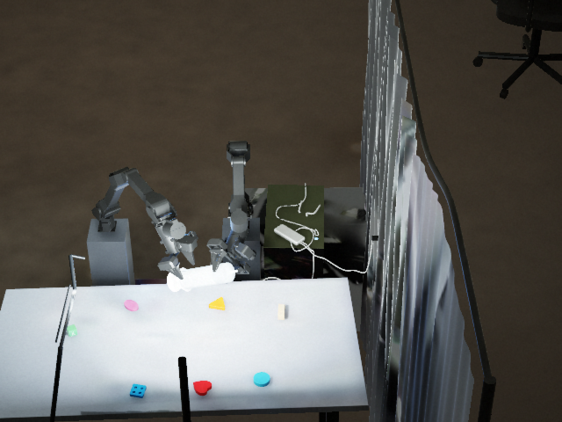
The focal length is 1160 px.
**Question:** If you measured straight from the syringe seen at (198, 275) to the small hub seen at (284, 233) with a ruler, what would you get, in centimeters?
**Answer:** 59 cm.

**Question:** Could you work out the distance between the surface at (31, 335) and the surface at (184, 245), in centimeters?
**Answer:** 60 cm.

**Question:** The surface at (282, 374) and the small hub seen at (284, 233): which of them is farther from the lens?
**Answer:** The small hub seen at (284, 233).

